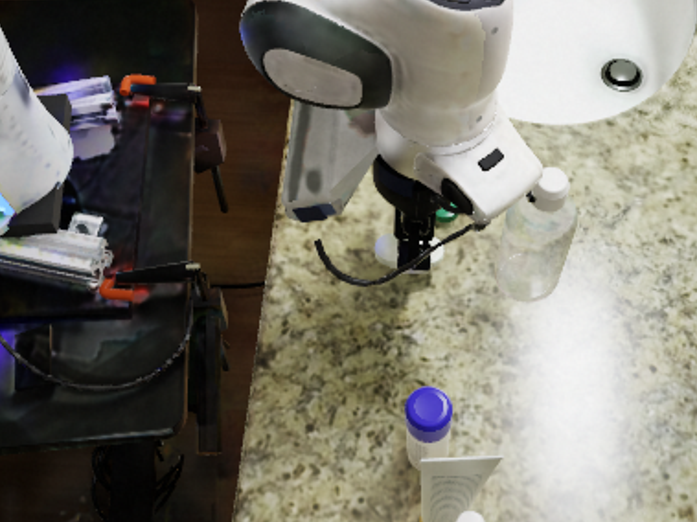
The estimated depth of point [162, 199] from the camera is 1105 mm.
Between point [653, 232] and point [56, 28], the lens is nearest to point [653, 232].
Judging by eye, point [273, 125] is 2091 mm from the camera.
Point [68, 311] has a depth from the camera of 1018 mm.
The scene depth at point [155, 147] is 1142 mm.
